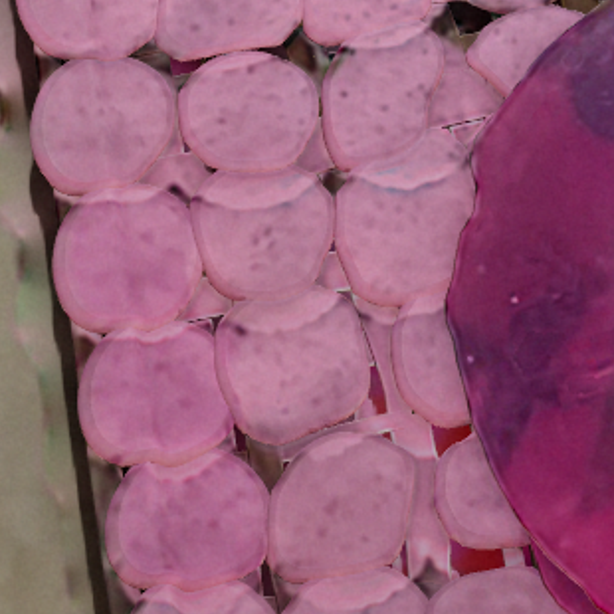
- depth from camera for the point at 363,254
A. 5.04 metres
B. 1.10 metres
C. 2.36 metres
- C
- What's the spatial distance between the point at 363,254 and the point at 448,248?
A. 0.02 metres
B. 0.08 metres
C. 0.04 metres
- C
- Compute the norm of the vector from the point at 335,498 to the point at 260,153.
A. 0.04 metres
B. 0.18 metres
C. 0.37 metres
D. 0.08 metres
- B
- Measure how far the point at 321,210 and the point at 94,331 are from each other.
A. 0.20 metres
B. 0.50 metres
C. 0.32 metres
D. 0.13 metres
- D
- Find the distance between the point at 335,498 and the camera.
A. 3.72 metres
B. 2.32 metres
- B
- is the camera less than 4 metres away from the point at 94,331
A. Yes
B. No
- A
